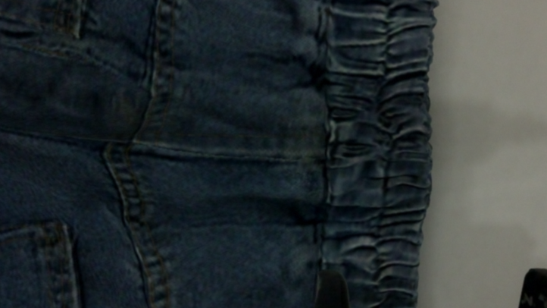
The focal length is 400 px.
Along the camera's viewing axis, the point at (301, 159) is 142 millimetres out.
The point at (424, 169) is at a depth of 146 millimetres.
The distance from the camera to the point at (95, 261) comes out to 164 millimetres.
